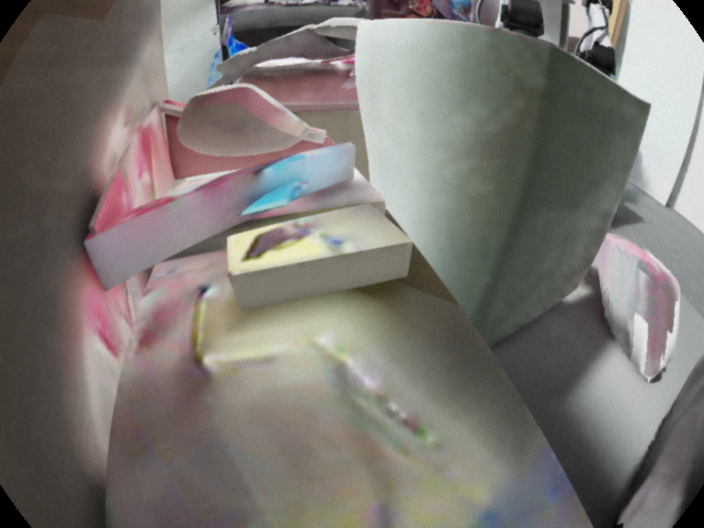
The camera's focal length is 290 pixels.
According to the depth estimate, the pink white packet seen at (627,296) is 0.241 m from the camera.
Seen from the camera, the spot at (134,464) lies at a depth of 0.062 m.
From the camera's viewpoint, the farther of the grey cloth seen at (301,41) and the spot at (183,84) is the spot at (183,84).
